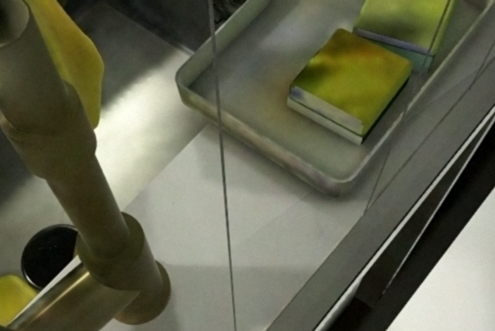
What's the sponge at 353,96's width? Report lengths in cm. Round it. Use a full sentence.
To fit around the sponge at 353,96, the fingers should spread 7 centimeters.

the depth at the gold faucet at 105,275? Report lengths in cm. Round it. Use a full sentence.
Seen from the camera, the gold faucet at 105,275 lies at a depth of 34 centimeters.

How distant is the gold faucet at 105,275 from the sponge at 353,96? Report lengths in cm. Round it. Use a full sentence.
A string stretched from the sponge at 353,96 to the gold faucet at 105,275 would measure 24 centimeters.

